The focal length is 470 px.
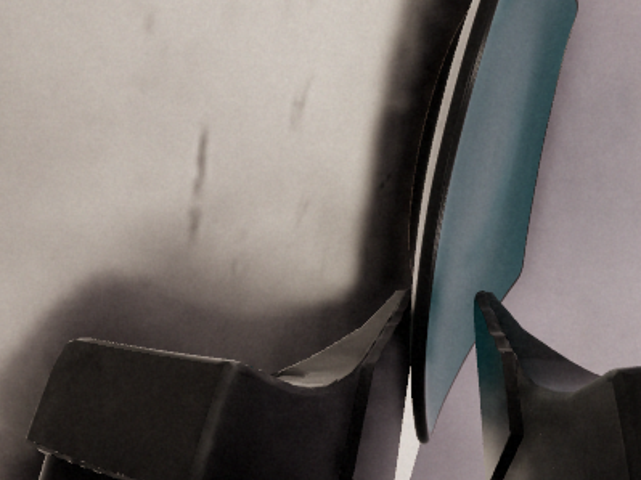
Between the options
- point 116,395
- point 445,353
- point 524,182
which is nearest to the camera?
point 116,395

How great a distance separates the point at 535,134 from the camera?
23.8 centimetres

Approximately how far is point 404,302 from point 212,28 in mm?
93

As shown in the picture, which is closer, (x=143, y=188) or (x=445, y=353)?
(x=143, y=188)

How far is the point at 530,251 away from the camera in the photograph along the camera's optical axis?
285mm

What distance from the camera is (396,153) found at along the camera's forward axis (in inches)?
4.69

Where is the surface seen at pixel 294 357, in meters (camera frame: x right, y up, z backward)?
(-0.006, -0.026, -0.103)

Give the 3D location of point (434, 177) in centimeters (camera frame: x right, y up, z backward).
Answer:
(2.4, 1.3, -9.7)

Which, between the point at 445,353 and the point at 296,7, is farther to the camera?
the point at 445,353

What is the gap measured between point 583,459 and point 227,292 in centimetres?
5.8

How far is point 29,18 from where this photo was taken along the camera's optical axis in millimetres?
36

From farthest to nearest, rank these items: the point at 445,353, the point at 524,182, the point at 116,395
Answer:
1. the point at 524,182
2. the point at 445,353
3. the point at 116,395

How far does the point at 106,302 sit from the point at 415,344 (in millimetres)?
80

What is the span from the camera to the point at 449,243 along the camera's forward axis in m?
0.15

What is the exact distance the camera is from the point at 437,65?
12.6 centimetres

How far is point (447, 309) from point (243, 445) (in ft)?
0.48

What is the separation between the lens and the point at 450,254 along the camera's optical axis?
15.9 cm

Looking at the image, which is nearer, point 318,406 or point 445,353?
point 318,406

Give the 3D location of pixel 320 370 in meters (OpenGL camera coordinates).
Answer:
(0.000, -0.023, -0.082)

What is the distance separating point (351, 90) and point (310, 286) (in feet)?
0.14

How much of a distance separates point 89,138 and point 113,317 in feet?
0.07

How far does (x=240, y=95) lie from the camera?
66 millimetres

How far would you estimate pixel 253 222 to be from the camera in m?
0.08
